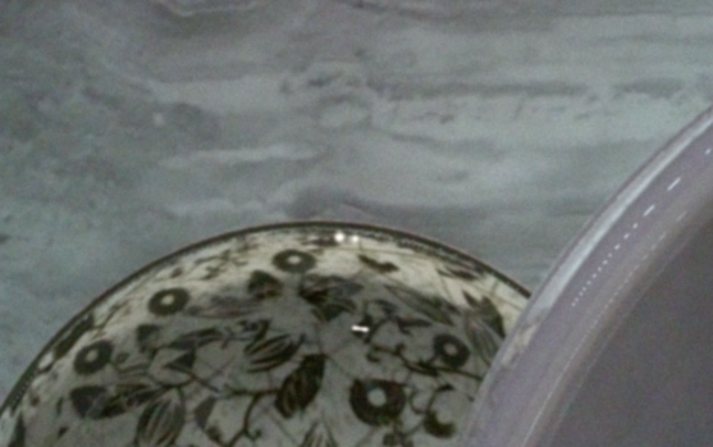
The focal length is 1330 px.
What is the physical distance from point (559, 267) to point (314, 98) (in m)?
0.18

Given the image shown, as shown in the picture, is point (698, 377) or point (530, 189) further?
point (530, 189)

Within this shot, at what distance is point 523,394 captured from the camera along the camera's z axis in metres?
0.08

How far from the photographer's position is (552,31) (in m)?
0.27

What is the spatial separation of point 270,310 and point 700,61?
0.338 feet

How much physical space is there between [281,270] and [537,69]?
79mm

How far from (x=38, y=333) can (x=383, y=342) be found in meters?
0.08

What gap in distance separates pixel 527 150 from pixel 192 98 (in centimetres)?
7.1

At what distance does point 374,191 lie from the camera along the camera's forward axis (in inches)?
10.74

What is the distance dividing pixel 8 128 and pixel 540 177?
0.368ft

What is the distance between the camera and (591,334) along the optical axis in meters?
0.08

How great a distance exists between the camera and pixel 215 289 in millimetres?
226

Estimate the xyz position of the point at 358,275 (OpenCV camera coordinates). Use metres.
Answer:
(0.000, 0.009, 0.225)

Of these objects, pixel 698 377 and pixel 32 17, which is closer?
pixel 698 377

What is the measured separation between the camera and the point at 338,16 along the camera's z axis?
27.9 cm

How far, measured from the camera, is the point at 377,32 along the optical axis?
0.910 ft

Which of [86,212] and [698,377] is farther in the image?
[86,212]

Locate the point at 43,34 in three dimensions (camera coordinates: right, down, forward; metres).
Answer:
(-0.067, -0.040, 0.285)

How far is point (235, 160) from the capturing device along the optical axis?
277 mm

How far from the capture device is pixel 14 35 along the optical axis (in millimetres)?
286

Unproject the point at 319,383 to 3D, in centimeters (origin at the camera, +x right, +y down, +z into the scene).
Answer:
(-0.7, 3.0, 24.8)
